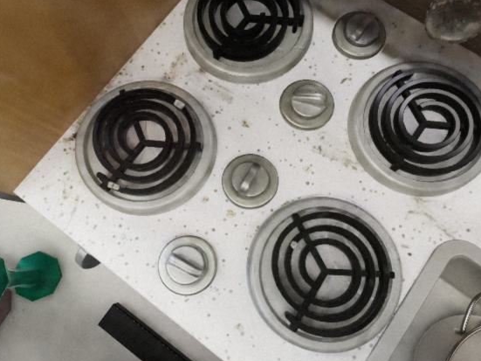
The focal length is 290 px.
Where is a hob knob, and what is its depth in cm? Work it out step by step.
Pixel: (253, 177)
Endpoints: (231, 179), (268, 179)
Apparent size = 268 − 231 = 37 px
Actual size ≈ 3.4 cm
Depth = focal length × actual size / apparent size = 290 × 3.4 / 37 = 26.6 cm
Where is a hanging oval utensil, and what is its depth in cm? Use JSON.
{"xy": [463, 2], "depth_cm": 21.4}
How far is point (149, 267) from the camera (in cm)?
26.5
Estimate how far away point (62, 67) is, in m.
0.246
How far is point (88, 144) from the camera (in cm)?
27.9
